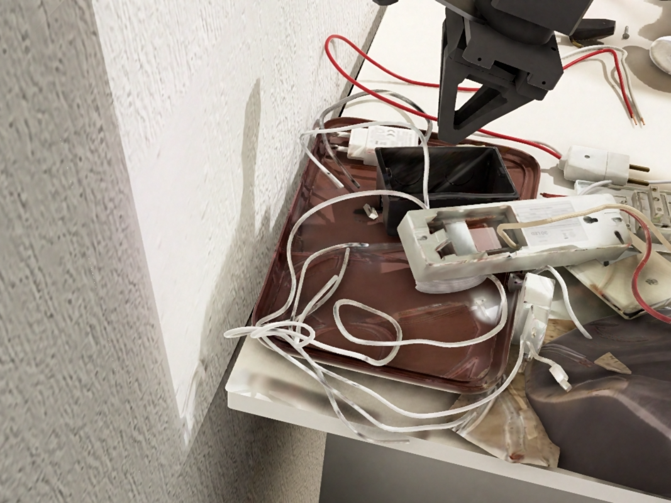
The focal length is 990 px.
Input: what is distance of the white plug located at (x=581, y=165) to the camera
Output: 80.4 cm
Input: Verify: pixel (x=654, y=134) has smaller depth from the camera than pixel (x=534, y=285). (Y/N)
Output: N
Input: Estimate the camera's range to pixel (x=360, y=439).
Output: 63.1 cm
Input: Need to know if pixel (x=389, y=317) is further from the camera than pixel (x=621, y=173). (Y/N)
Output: N
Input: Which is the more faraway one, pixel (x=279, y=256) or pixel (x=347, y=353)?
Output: pixel (x=279, y=256)
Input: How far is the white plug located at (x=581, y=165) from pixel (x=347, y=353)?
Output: 31.1 cm
